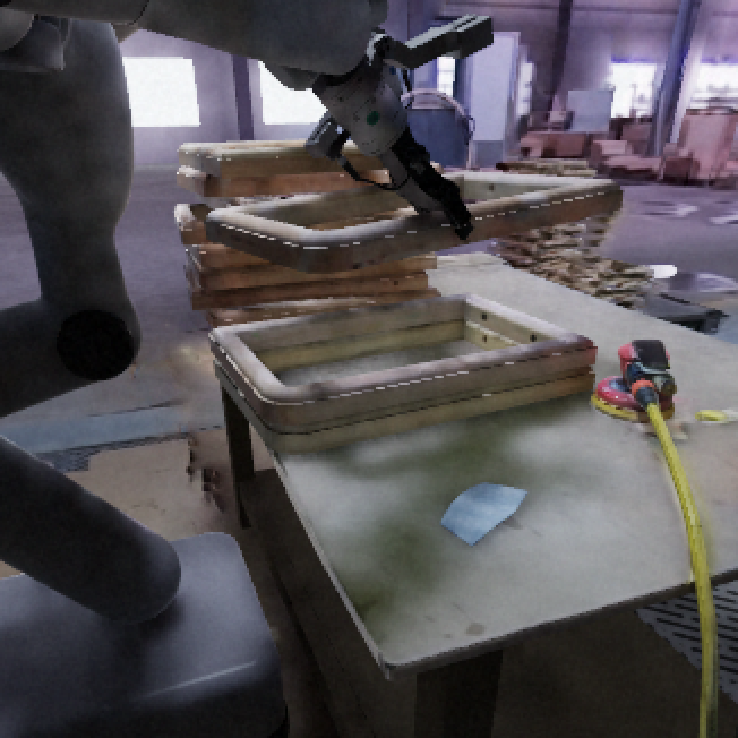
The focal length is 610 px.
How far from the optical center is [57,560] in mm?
937

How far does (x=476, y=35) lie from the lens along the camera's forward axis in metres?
0.645

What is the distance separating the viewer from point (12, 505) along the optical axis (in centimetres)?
89.4

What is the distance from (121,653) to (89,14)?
0.985 meters

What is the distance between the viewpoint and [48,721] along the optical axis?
34.66 inches

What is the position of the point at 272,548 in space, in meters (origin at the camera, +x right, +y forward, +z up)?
(-0.246, 1.472, -0.468)

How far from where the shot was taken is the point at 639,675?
1.096 m

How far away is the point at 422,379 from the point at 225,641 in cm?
65.1

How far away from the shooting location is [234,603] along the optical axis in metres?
1.142

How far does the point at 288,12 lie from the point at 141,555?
34.37 inches

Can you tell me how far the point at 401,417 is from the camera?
0.765 m

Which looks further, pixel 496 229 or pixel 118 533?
pixel 118 533

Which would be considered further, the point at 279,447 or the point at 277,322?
the point at 277,322

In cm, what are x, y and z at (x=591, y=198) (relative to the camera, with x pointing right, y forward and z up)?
(28.9, 85.2, 21.0)

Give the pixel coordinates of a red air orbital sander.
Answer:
(634, 385)

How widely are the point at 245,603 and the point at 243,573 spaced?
10.0cm

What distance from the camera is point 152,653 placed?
3.336ft

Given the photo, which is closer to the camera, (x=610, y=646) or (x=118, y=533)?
(x=118, y=533)
